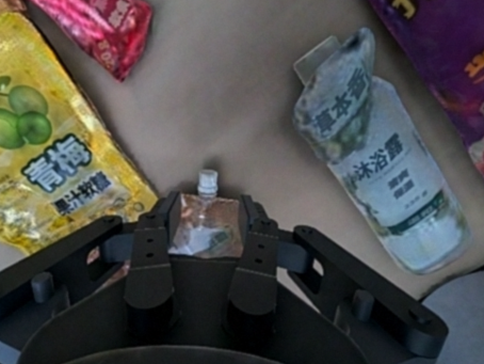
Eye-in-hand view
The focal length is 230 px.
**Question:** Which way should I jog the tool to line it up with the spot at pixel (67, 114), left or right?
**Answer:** left

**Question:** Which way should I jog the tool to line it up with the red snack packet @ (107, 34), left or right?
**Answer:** left

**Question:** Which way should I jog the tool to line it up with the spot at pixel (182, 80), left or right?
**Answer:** left

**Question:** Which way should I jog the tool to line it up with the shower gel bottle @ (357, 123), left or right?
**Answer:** right

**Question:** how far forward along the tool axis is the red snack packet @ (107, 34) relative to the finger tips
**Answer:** around 0.062 m

